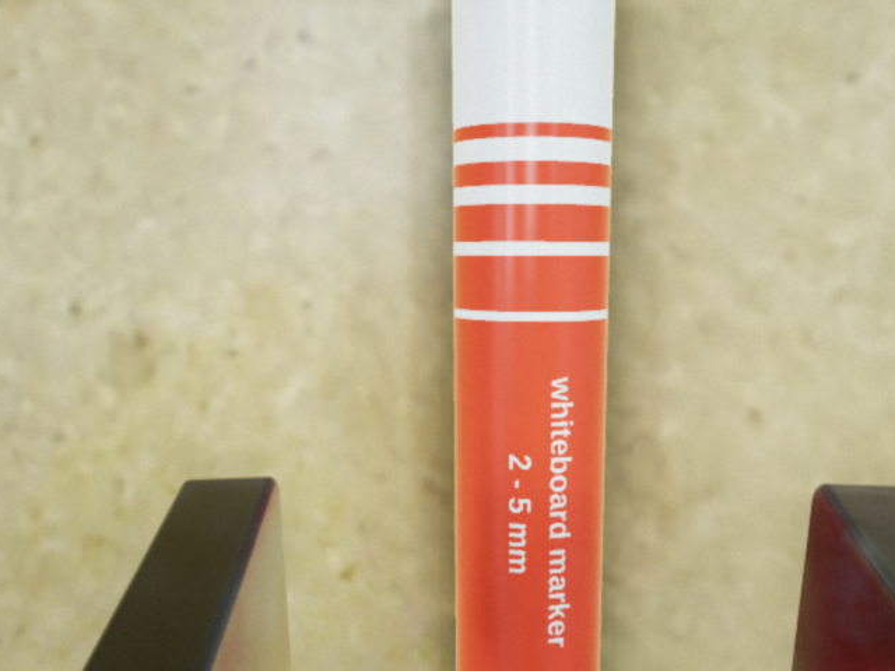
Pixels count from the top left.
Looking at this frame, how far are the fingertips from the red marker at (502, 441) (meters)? Approximately 0.028 meters.
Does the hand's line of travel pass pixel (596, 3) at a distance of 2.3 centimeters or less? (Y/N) N
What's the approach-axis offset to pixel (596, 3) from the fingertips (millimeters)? About 41 millimeters.
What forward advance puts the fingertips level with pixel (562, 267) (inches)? 1.3 inches from the fingertips.
